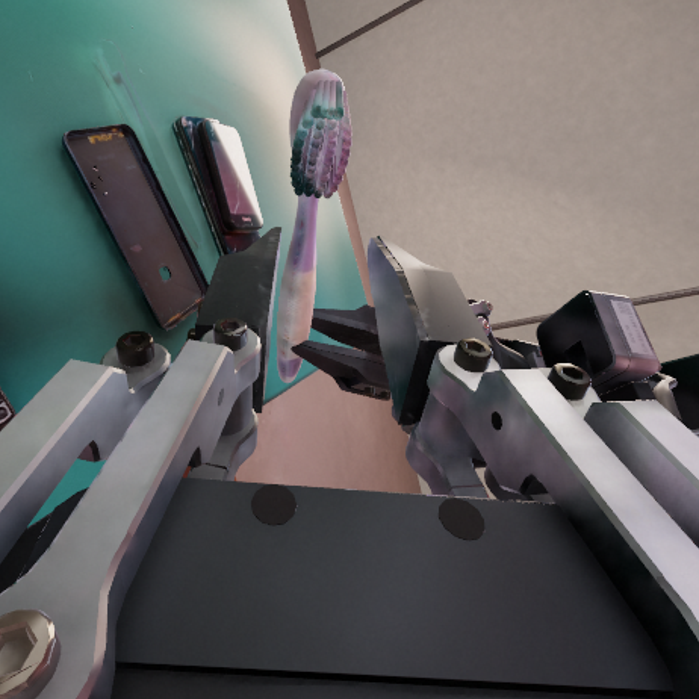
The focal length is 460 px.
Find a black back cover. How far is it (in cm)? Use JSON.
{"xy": [127, 218], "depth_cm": 38.3}
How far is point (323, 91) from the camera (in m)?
0.102
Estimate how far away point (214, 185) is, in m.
0.468
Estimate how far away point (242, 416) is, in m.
0.076
